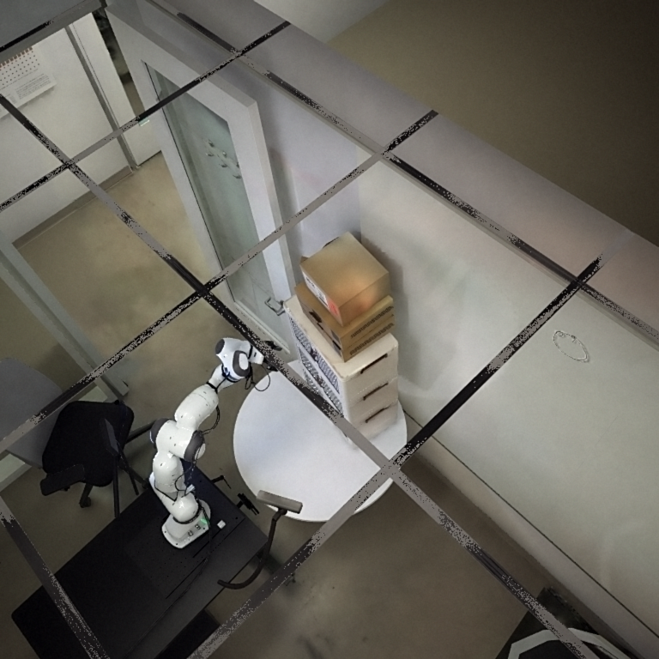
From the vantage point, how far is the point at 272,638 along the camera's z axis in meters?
3.585

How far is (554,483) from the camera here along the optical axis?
2722 mm

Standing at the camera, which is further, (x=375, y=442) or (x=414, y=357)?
(x=375, y=442)

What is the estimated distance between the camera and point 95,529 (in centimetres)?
397.1

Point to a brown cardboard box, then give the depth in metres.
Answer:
(379, 332), 2.670 metres

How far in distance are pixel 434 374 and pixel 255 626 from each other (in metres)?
1.842

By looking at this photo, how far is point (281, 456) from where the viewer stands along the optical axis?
3.360 m

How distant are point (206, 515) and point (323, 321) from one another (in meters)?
1.052

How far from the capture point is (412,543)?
12.416 ft

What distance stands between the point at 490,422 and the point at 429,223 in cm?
107.7

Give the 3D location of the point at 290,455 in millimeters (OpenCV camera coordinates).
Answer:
(-202, 652, 3358)

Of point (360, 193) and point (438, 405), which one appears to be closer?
point (360, 193)

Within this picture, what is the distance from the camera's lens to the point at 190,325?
4.671m

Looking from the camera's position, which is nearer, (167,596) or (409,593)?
(167,596)

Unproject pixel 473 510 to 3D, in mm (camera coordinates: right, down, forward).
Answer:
(855, 1075, 3854)

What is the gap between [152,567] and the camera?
2854 mm

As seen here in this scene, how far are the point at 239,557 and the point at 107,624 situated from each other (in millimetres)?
612

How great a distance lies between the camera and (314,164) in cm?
249.1
